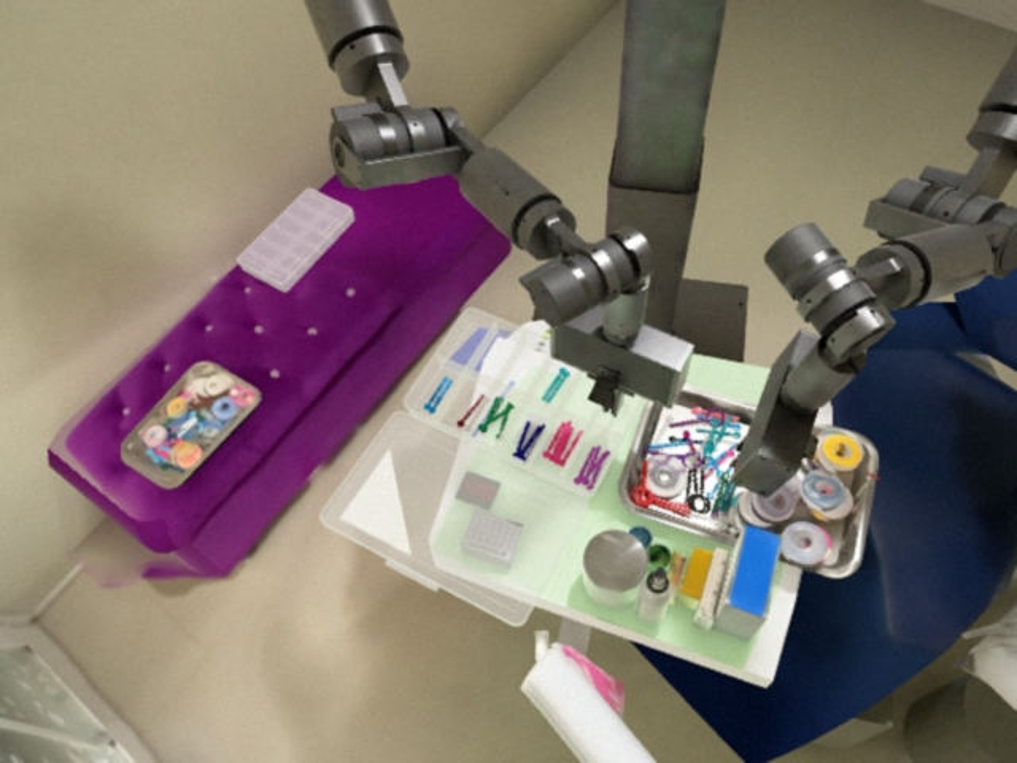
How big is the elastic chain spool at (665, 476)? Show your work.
Real size ≈ 5.4 cm
Opposite edges: (646, 476), (687, 478)
Size in the image = √((687 − 646)² + (478 − 476)²) = 41 px
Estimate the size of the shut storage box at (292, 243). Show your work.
Real size ≈ 30.9 cm
Opposite edges: (259, 277), (336, 200)
Size in the image = √((336 − 259)² + (277 − 200)²) = 109 px
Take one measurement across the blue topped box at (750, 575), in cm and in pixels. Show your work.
Real size ≈ 13.9 cm
Opposite edges: (735, 637), (763, 529)
Size in the image = √((763 − 735)² + (637 − 529)²) = 112 px
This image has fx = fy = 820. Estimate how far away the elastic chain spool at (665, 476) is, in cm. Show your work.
Distance from the camera = focal length × real size ÷ size in the image = 820 × 5.4 ÷ 41 = 108.0 cm
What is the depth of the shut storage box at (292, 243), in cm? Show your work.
Distance from the camera = focal length × real size ÷ size in the image = 820 × 30.9 ÷ 109 = 232.5 cm
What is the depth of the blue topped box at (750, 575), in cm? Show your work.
Distance from the camera = focal length × real size ÷ size in the image = 820 × 13.9 ÷ 112 = 101.8 cm
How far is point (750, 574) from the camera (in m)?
0.929
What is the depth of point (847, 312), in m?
0.725
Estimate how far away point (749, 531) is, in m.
0.955
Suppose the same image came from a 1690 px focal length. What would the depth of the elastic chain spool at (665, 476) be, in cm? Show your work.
Distance from the camera = focal length × real size ÷ size in the image = 1690 × 5.4 ÷ 41 = 222.6 cm
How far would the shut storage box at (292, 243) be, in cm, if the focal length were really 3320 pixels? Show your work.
Distance from the camera = focal length × real size ÷ size in the image = 3320 × 30.9 ÷ 109 = 941.2 cm
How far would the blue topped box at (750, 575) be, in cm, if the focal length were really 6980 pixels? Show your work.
Distance from the camera = focal length × real size ÷ size in the image = 6980 × 13.9 ÷ 112 = 866.3 cm
